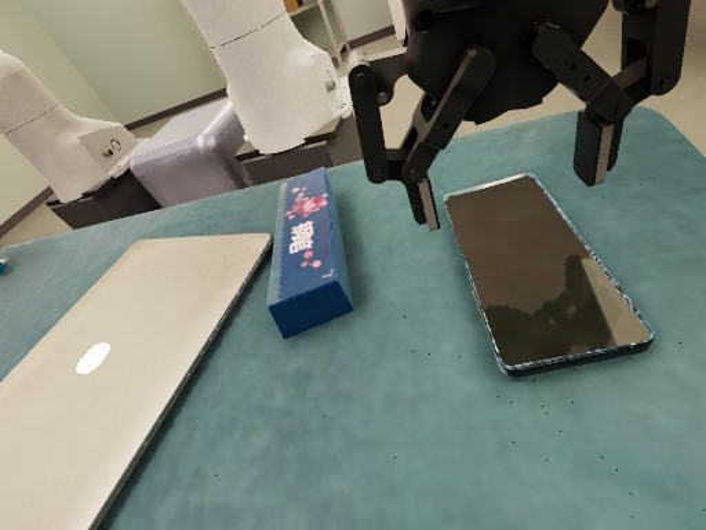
(1) How far does the camera sit from the black smartphone near (x=497, y=225)?
(A) 15.1 in
(B) 10.2 in
(C) 22.3 in
(D) 6.9 in
Solution: (B)
(2) Could you estimate how far the silver laptop near (x=59, y=396) is from the camera?
(A) 23.2 in
(B) 11.4 in
Solution: (B)
(3) Is the dark blue long box near (x=301, y=236) farther from the camera than the surface at (x=535, y=256), or is it the other way around?
(A) the dark blue long box near (x=301, y=236)
(B) the surface at (x=535, y=256)
Solution: (A)
(4) At what distance from the camera does the surface at (x=384, y=323) appear?
(A) 5.3 in
(B) 1.6 in
(C) 2.9 in
(D) 9.7 in
Solution: (D)
(5) Estimate how far from the lens the surface at (x=153, y=434) is.
(A) 5.8 in
(B) 9.5 in
(C) 3.6 in
(D) 2.2 in
Solution: (B)
(6) Tell me the distance between the surface at (x=153, y=434) and the black smartphone near (x=497, y=225).
(A) 50.7 in
(B) 23.5 in
(C) 109.6 in
(D) 10.9 in
Solution: (D)
